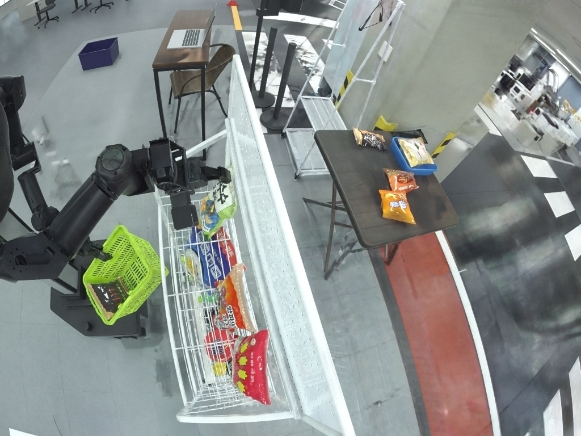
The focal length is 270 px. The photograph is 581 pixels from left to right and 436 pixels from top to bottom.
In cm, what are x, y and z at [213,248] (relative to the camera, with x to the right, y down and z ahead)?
(-26.0, 10.5, 87.3)

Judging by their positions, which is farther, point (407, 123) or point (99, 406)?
point (407, 123)

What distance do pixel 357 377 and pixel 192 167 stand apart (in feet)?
5.436

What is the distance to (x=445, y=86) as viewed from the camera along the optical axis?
1.386 meters

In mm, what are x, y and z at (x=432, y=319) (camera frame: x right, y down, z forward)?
(1145, 820, 1831)

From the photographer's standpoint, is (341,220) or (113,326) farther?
(341,220)

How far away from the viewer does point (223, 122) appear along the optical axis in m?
2.405

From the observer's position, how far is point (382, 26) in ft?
4.721

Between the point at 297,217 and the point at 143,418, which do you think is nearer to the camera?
the point at 143,418

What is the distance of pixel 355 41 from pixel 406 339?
2441 mm

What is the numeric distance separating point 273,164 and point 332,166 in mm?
969

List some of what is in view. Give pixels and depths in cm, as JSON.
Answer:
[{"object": "snack rack", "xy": [308, 413], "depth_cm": 33.4}, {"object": "green basket", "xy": [134, 294], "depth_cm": 84.9}, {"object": "white metal rack", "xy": [324, 112], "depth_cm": 204.8}, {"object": "orange-brown snack bag", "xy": [396, 184], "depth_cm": 136.7}]

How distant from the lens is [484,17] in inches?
35.75

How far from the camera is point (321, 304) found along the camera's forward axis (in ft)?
5.714

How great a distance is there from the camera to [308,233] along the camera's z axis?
1.995 metres

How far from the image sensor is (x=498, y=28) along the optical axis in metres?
0.959

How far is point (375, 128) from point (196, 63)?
50.10 inches

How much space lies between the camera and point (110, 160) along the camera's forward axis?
389 mm
